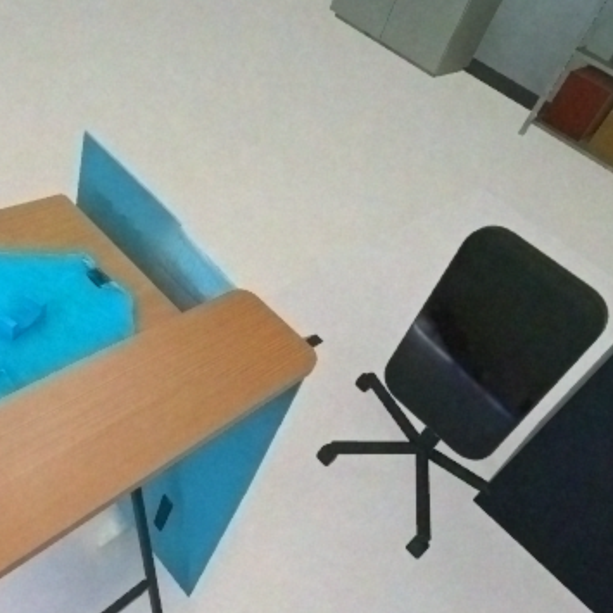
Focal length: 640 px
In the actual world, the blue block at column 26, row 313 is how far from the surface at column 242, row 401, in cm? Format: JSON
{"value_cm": 33.6}
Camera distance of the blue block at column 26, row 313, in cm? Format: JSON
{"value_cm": 81.6}
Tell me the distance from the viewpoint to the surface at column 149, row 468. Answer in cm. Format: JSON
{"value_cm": 59.5}
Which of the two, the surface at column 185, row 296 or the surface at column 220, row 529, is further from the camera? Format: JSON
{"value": "surface at column 220, row 529"}
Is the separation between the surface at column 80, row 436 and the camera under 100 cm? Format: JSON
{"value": true}
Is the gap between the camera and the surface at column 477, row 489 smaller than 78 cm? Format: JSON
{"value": false}
